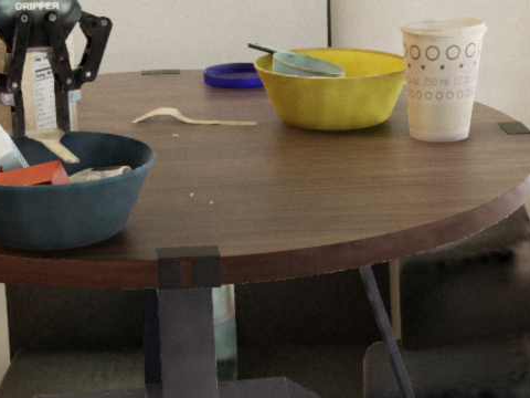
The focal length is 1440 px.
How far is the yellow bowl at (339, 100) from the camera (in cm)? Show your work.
Real size: about 14.8 cm
Opposite edges: (265, 88), (401, 88)
Size in pixels = 401 - 265 = 136 px
Distance from the camera = focal length * real size / size in pixels = 1440 * 14.8 / 136 = 156.7 cm
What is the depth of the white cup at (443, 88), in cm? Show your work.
Real size: about 13.7 cm
Opposite edges: (443, 17), (443, 141)
Size in pixels = 141 - 17 = 124 px
Distance from the camera = focal length * real size / size in pixels = 1440 * 13.7 / 124 = 159.1 cm
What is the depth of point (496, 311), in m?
2.190
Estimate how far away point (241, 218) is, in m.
1.261
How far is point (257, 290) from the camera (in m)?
2.773
